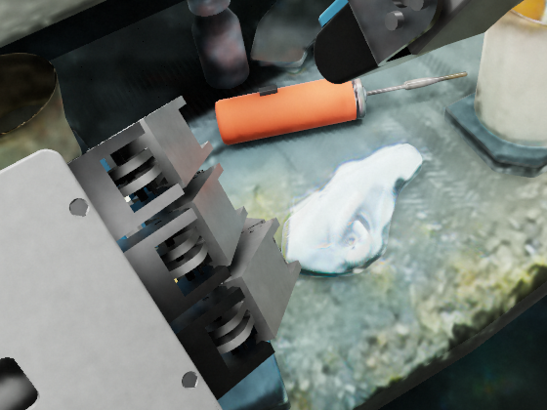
Which one is farther, camera-wise: the dark grey bottle at <207, 31> or the white crumpled rag at <333, 245>? Tell me briefly.

The dark grey bottle is farther.

camera distance: the point at <506, 268> less than the dark tile at <475, 135>?

Yes.

Give me the range from the camera to the point at <231, 152>. [inches] Tell me briefly.

19.1 in or so.

From this vantage point, how far off is the point at <199, 151>? [inches] Tell me briefly.

Depth: 9.1 in.

Of the point at <333, 274> and the point at <292, 139>, which lies nearer to the camera? Tell me briefly.

The point at <333, 274> sits closer.

How far is it from the point at <231, 152> over to the white crumpled rag at <333, 245>? [inches] Tell me briefly.

Around 5.4 in.

